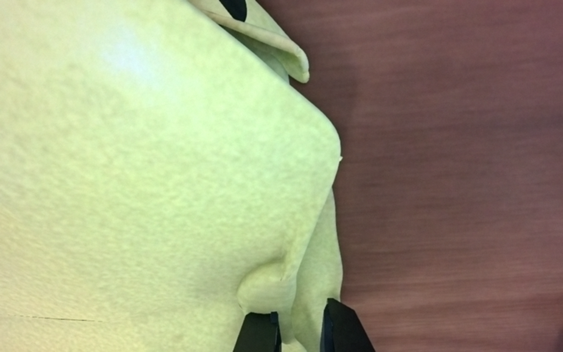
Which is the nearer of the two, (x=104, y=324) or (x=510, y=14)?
(x=510, y=14)

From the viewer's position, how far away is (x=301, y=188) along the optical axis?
0.071 m

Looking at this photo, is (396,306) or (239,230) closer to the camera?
(239,230)

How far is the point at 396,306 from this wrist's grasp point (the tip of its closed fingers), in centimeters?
4.3

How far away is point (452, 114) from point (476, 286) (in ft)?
0.245

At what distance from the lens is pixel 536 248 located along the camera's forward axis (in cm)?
10.5

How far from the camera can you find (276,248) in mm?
87

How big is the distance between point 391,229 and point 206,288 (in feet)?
0.219

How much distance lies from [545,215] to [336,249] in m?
0.072

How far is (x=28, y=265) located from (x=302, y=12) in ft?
0.340

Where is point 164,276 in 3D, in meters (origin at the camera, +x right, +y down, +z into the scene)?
(-0.037, 0.032, 0.090)

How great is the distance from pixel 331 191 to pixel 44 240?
0.259ft

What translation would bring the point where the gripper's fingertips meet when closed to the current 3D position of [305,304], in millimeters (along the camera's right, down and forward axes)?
(3, -1, 8)

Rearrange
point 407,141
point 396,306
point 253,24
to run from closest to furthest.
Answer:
point 253,24 < point 407,141 < point 396,306

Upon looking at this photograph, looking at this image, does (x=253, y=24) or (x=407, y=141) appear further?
(x=407, y=141)

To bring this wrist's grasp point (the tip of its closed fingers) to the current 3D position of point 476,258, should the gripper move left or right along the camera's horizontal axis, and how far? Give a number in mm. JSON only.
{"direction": "right", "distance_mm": 66}

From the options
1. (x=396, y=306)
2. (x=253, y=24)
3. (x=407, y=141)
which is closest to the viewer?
(x=253, y=24)

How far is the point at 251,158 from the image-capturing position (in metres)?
0.063

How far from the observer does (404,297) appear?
0.118m

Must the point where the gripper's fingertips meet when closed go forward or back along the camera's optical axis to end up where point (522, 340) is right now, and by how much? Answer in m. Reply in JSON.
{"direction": "forward", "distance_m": 0.023}

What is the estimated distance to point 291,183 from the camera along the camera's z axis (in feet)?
0.228

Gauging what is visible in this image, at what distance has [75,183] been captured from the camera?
0.207 feet

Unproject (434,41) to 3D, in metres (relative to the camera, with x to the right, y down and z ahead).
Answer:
(0.039, -0.034, 0.074)

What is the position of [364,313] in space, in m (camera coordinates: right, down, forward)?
(0.035, 0.058, 0.122)

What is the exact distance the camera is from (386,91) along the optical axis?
80 mm

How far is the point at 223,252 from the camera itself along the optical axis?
0.085 m
